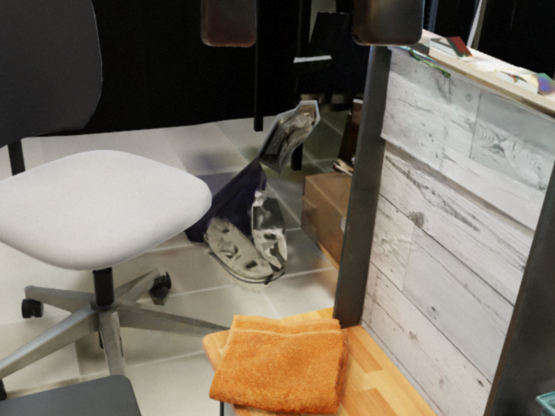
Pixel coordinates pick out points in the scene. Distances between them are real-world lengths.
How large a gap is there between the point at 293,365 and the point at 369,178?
0.284 m

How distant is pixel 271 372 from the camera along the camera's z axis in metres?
0.908

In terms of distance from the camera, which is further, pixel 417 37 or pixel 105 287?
pixel 105 287

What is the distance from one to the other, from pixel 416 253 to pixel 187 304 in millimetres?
1305

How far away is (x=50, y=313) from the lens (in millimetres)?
2008

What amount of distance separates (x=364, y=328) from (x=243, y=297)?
1111 mm

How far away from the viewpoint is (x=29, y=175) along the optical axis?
1.666 m

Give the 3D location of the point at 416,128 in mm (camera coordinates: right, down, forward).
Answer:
(174, -100, 830)

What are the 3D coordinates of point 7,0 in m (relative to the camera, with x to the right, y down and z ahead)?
(-0.644, -0.496, 1.588)

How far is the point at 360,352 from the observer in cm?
99.6

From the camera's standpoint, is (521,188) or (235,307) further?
(235,307)

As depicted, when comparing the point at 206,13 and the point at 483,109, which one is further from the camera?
the point at 483,109

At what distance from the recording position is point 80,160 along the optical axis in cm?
176.4

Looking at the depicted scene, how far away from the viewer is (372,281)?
1003mm

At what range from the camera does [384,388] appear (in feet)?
3.043

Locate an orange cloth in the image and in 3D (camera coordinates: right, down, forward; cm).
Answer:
[311, 359], at (4.8, 21.6, 94.2)

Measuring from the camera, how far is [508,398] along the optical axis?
0.704 m

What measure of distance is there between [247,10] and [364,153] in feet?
2.166
